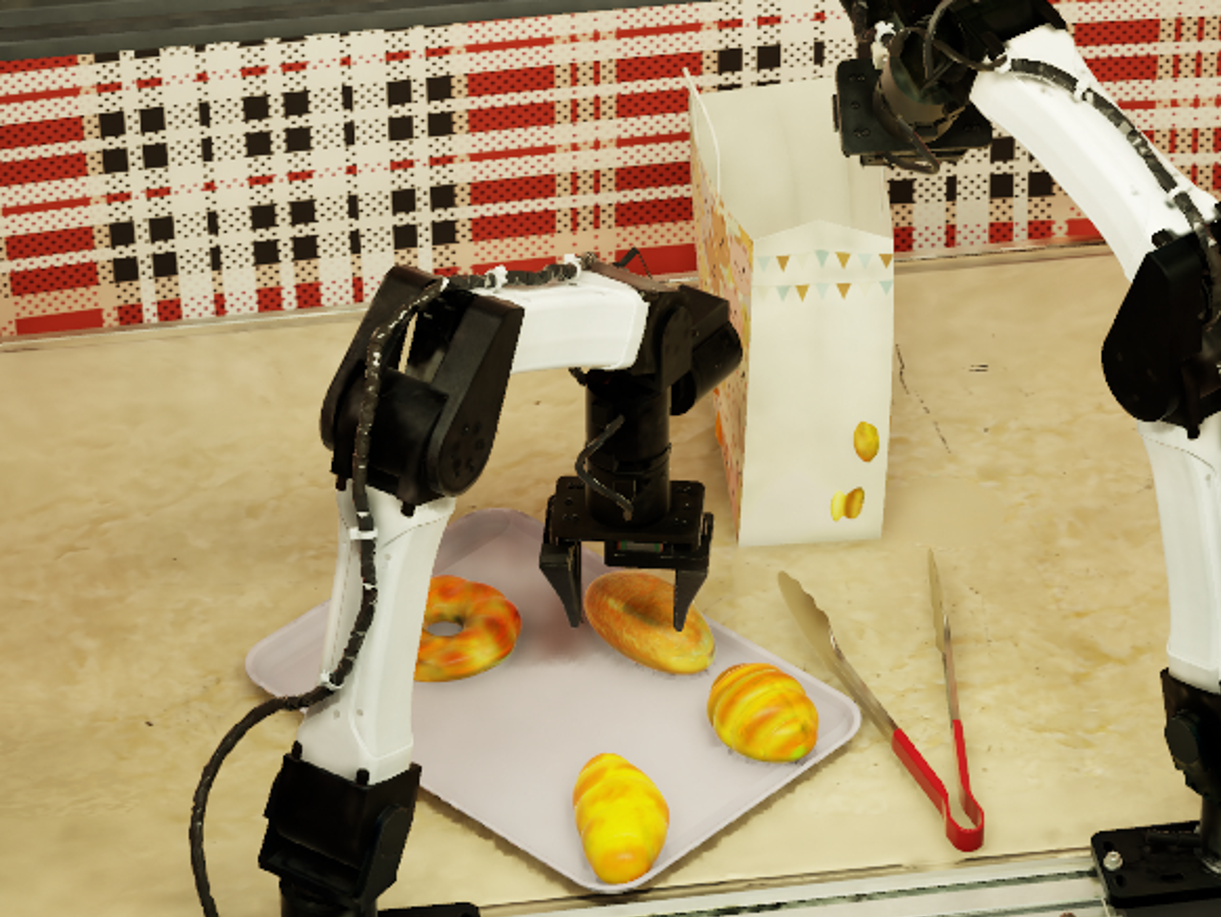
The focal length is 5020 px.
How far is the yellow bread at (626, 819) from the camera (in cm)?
338.2
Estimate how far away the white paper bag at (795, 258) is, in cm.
370.2
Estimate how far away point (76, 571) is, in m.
3.640
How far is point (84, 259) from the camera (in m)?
3.889
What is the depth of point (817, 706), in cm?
351.2
